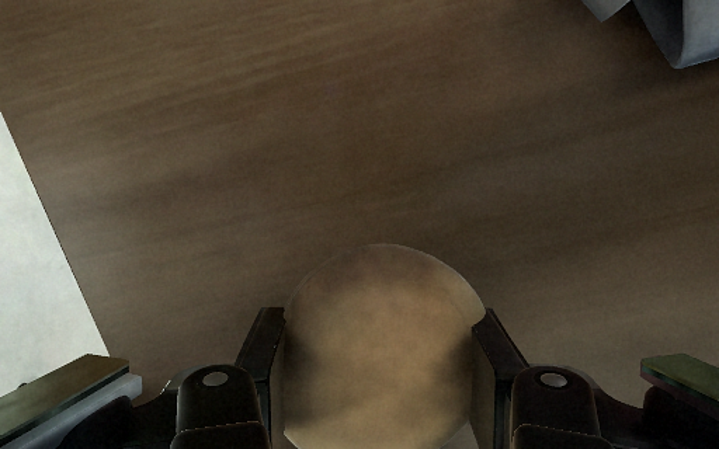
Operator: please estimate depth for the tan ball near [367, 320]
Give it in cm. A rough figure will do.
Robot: About 12cm.
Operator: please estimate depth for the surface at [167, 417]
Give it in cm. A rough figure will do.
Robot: About 9cm.
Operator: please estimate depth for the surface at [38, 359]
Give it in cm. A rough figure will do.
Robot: About 103cm.
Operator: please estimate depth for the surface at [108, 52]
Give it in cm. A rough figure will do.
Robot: About 16cm.
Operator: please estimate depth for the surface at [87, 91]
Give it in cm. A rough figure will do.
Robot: About 16cm.
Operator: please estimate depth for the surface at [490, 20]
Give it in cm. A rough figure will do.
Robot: About 15cm.
